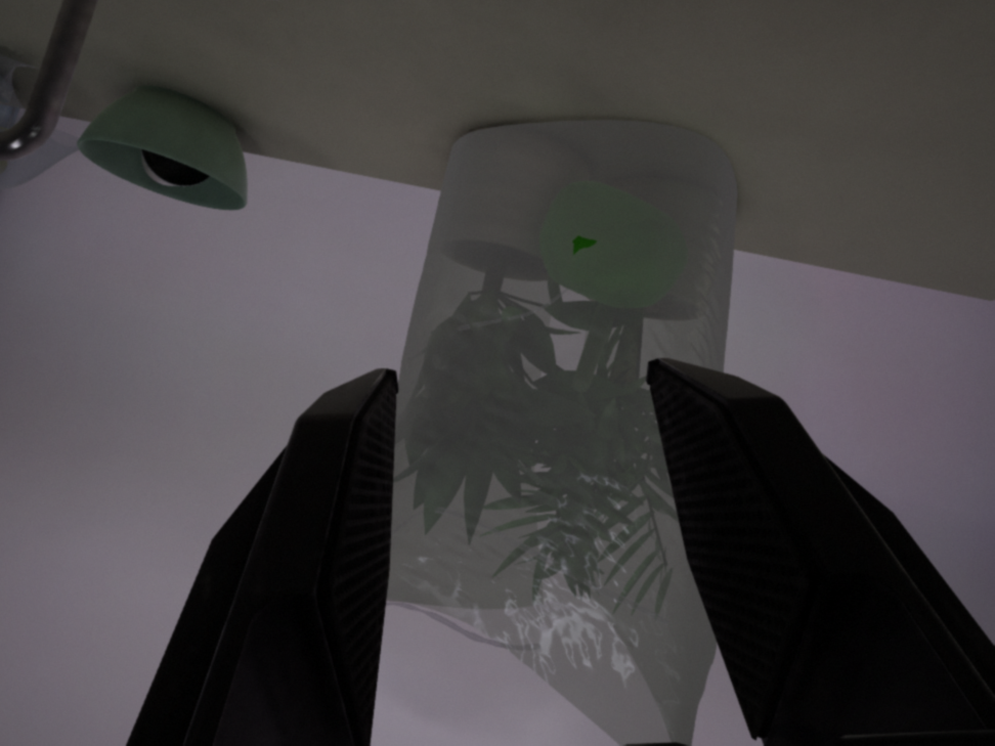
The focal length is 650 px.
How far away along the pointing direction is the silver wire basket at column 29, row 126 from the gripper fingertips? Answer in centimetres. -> About 0.8 centimetres, forward only.
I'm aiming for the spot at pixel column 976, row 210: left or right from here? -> Right, as far as I can tell.
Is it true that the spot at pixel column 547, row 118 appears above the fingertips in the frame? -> Yes.
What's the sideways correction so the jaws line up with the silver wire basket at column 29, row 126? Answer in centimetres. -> From here, 7.3 centimetres left.
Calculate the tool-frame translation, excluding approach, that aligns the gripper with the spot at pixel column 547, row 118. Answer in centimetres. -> Move the gripper 4.6 centimetres right and 2.2 centimetres down.
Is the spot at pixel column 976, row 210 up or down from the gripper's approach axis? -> Move down.
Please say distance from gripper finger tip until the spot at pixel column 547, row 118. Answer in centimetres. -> 35.1 centimetres from the fingertips.
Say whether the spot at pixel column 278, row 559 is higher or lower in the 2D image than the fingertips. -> In the 2D image, the spot at pixel column 278, row 559 appears lower than the fingertips.
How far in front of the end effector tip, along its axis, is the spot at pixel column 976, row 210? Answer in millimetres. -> 298 millimetres forward.
